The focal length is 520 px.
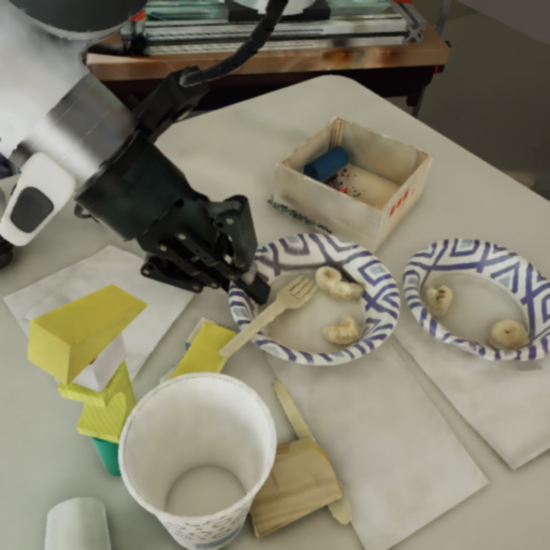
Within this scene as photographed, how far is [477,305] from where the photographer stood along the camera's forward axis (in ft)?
1.719

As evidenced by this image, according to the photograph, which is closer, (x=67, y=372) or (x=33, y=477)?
(x=67, y=372)

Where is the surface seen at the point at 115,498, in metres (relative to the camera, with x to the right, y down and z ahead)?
(-0.117, 0.164, 0.380)

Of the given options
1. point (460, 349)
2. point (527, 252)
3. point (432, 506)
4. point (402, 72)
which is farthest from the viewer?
point (402, 72)

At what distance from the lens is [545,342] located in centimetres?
45.6

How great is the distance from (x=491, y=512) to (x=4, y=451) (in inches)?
14.70

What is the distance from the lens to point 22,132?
1.125 ft

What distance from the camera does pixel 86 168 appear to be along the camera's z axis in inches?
14.12

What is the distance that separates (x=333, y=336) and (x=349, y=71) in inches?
24.17

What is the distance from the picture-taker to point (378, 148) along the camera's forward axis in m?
0.629

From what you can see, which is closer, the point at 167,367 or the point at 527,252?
the point at 167,367

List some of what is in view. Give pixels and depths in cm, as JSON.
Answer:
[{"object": "wooden box", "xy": [396, 170], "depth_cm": 63.2}, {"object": "white paper cup", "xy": [182, 437], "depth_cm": 36.0}, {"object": "beige fork", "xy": [239, 341], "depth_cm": 40.7}, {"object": "yellow block", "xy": [66, 347], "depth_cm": 26.1}]

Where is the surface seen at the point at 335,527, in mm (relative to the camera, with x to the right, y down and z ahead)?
(44, 184, 376)

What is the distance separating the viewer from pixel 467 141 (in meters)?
2.064

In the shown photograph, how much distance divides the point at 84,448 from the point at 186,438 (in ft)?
0.319

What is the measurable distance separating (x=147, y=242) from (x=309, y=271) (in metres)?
0.163

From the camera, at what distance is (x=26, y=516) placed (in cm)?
36.8

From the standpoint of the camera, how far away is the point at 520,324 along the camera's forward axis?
1.622ft
